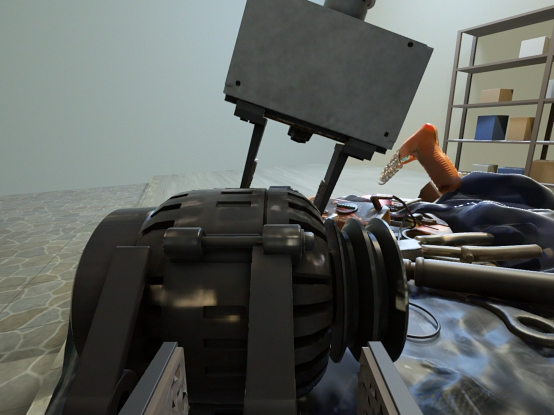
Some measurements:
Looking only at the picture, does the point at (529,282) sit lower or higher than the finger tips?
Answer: Higher.
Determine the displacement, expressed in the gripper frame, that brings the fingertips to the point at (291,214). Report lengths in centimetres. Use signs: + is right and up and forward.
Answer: (+0.9, +3.4, +7.5)
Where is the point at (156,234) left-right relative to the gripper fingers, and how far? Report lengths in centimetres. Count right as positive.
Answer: -6.0
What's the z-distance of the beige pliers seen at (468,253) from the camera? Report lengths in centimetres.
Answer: 34.3
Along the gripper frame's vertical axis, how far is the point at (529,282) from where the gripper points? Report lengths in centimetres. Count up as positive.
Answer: -5.7
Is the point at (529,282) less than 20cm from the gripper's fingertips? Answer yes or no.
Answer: No.
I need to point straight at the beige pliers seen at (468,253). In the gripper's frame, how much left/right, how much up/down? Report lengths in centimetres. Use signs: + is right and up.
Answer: (+22.1, -5.8)
